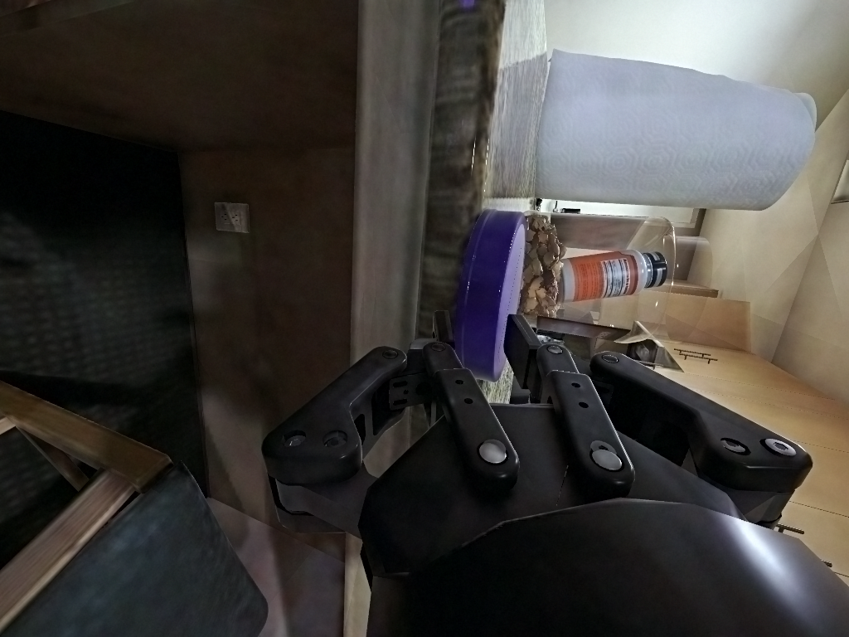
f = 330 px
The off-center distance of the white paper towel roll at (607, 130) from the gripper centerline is 19.2 cm to the right.
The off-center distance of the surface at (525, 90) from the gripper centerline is 5.6 cm to the right.
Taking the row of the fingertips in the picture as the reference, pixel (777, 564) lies below it.
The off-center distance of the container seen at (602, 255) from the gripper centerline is 13.6 cm to the right.
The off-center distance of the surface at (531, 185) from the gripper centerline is 11.1 cm to the right.
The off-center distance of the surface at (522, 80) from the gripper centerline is 4.8 cm to the right.
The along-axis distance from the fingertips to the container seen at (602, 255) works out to 14.6 cm.
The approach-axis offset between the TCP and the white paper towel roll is 29.8 cm.
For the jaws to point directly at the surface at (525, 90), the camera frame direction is up.
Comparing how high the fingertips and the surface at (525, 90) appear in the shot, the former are lower.
